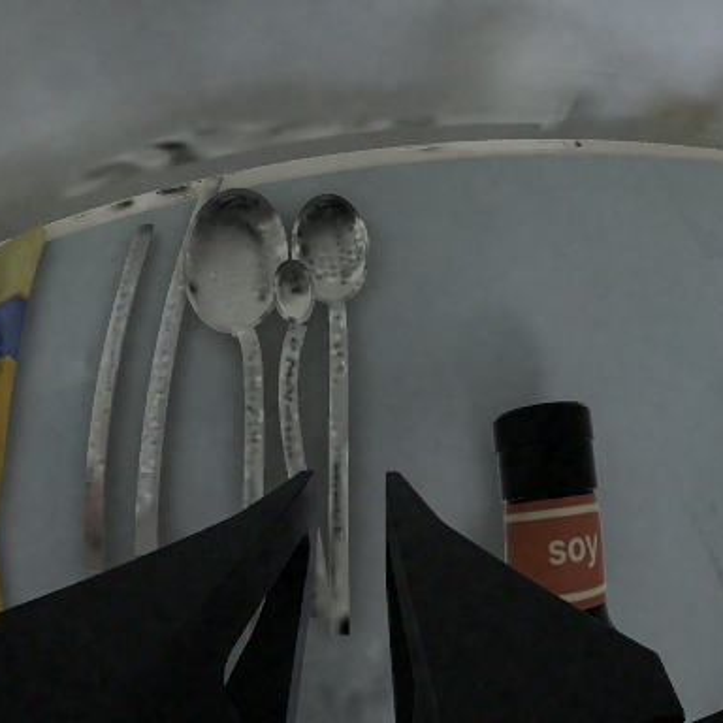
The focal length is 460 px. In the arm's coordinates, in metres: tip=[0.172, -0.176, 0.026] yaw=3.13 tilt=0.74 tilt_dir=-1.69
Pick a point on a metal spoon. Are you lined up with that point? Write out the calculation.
Metal spoon: pixel (330, 217)
Where the gripper would land if lowered straight down: (346, 503)
Error right in the picture ≈ -0.009 m
Error up in the picture ≈ 0.112 m
Picture right, in the arm's axes = (cos(yaw), sin(yaw)) = (cos(3.13), sin(3.13)) = (-1.000, 0.012)
Picture up, in the arm's axes = (-sin(yaw), cos(yaw)) = (-0.012, -1.000)
Move = error right × picture right + error up × picture up = -0.009 × (-1.000, 0.012) + 0.112 × (-0.012, -1.000) = (0.008, -0.112) m
Goal = tip + move = (0.172, -0.176) + (0.008, -0.112) = (0.180, -0.288) m
Distance to move = √(0.008² + (-0.112)²) = 0.112 m
Lined up (within 0.02 m)? 0.112 ≥ 0.02, so no
